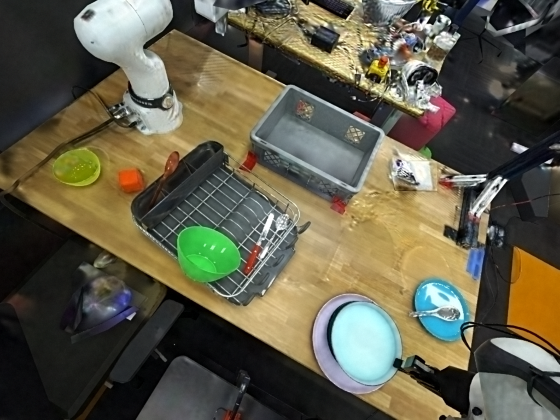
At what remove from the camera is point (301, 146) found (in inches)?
38.53

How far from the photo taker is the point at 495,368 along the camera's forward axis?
35.0 cm

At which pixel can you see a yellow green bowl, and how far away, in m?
[76, 168], 0.807 m

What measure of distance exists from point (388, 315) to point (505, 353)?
32.7cm

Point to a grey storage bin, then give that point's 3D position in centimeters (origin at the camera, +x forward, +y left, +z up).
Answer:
(336, 166), at (96.5, -21.0, 16.3)

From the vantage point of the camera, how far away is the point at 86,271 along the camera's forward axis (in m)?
0.872

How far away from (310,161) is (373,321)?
22.32 inches

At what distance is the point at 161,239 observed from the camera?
2.383 feet

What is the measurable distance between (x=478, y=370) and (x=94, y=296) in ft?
3.204

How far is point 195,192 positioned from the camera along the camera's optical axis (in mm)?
800

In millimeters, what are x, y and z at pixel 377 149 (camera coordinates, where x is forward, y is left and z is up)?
(876, -330, 207)

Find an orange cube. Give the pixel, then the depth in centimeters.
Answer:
(130, 185), 77.6 centimeters

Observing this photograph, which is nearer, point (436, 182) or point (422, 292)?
point (422, 292)

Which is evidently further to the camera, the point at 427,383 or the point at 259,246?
the point at 259,246

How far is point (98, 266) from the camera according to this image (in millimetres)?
870

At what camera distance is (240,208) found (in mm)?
809

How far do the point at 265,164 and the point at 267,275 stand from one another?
1.417ft

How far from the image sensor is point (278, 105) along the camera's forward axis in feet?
2.981

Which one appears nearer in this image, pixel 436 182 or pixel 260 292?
pixel 260 292

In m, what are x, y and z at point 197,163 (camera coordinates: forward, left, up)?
(0.779, 0.250, 0.140)

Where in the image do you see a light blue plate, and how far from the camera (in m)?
[359,341], 0.642 m
